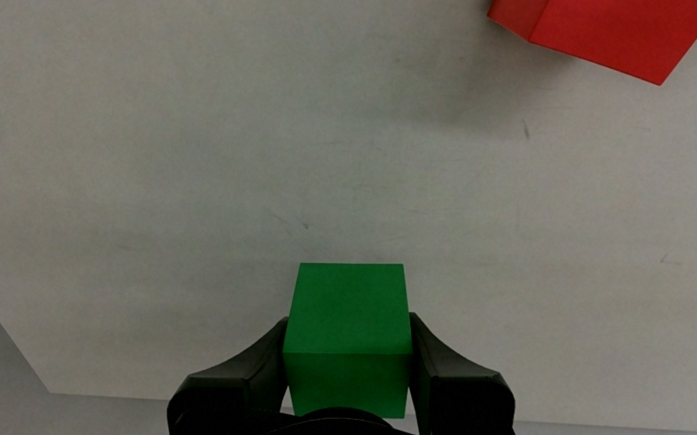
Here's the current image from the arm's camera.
how far away is the green cube near (326, 339) from the spot at (21, 312)
(Unit: mm) Reply in plain English. Best guess: 267 mm.
Less than 100 mm between the lens and the spot at (3, 122)? no
Tell me how far into the scene the spot at (16, 282) sits, measured from the camera. (Unit: mm) Reply in plain English. Roughly 265 mm from the viewpoint.
Find the distance between the green cube near (326, 339) and the camera. (Unit: mm) Reply in plain English. Somewhere near 150 mm.
